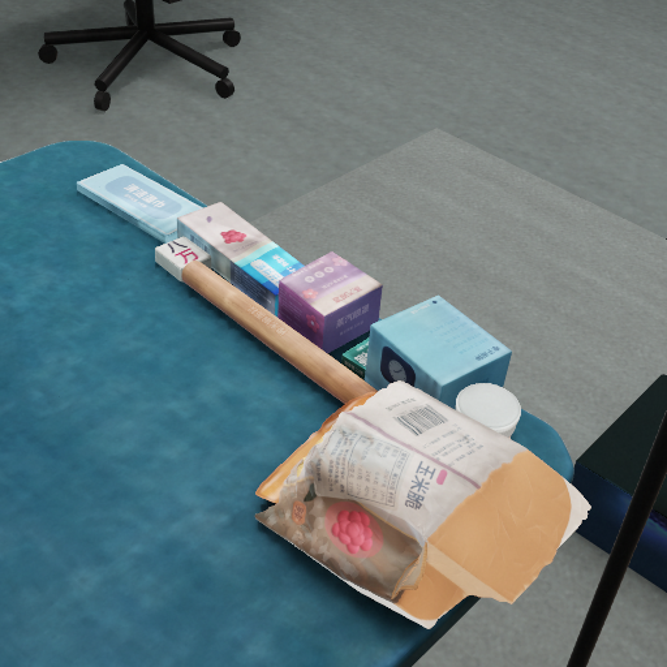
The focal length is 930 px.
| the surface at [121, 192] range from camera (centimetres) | 98.0 |
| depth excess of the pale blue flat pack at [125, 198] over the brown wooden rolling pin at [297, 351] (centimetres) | 17.9 |
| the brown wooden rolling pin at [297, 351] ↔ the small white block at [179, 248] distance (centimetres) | 19.0 |
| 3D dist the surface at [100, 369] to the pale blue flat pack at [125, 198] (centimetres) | 24.9 |
